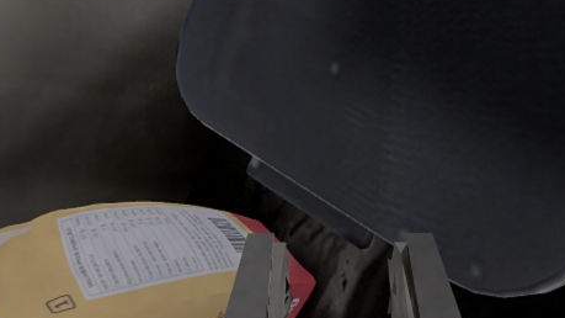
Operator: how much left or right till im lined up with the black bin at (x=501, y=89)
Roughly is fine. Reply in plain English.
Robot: 4 cm to the right to line up with the black bin.
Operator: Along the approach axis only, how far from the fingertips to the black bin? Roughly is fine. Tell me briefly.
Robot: I'd say 6 cm.
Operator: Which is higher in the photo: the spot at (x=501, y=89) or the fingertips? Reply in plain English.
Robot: The spot at (x=501, y=89) is higher in the photo.
